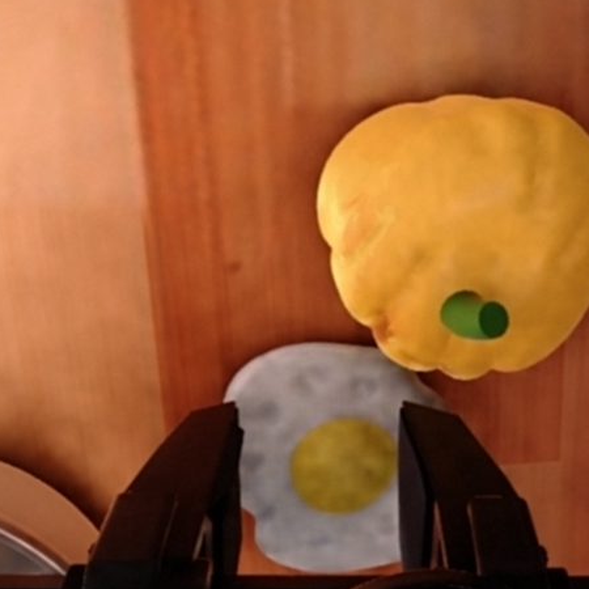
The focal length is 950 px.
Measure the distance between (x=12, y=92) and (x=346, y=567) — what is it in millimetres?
125

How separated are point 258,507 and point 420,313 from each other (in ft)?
0.24

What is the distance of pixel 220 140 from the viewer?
19.0 cm

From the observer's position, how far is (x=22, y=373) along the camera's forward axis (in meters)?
0.21

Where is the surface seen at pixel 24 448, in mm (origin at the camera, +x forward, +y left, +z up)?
(212, 59, -34)

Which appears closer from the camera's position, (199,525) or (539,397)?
(199,525)

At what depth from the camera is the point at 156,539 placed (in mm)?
126

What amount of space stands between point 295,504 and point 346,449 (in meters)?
0.02

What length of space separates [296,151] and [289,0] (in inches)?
1.14

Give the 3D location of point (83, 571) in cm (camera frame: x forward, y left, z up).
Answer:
(13.4, 2.9, -3.8)

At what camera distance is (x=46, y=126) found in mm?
189

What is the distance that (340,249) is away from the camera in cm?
16.5

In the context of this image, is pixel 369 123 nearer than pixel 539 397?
Yes

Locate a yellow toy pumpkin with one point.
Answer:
(479, 187)

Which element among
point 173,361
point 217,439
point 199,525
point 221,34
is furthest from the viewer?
point 173,361

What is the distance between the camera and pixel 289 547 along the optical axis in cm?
21.4

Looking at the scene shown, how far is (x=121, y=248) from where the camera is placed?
7.76 inches

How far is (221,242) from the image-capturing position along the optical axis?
197 millimetres
